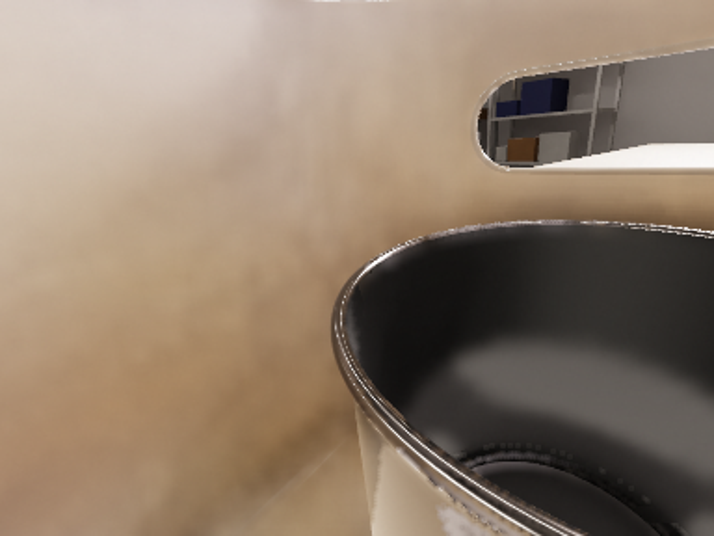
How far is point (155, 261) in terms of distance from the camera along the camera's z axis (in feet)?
0.277

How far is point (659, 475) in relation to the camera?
8.2 cm

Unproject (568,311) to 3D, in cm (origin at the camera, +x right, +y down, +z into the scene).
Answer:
(5.8, 1.2, 8.8)

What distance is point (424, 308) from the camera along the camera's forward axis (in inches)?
3.33

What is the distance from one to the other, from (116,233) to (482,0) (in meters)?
0.112

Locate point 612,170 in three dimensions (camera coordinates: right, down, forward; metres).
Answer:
(0.068, -0.026, 0.083)

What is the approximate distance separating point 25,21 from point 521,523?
0.102 m

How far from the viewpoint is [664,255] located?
7.0cm

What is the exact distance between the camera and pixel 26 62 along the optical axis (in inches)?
2.67

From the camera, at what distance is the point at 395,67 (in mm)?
108

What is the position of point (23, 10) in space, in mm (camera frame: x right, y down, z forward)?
(-58, -46, 67)

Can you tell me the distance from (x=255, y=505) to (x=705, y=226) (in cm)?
14.3

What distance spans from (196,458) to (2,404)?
43 mm

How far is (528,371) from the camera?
0.098 meters

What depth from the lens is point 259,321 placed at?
0.105m

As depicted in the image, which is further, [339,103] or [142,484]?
[339,103]

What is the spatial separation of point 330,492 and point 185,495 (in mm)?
41

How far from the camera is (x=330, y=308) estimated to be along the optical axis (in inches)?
4.88

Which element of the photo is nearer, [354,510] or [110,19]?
[110,19]

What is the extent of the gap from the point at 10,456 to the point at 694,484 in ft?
0.479

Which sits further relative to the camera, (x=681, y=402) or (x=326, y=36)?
(x=326, y=36)
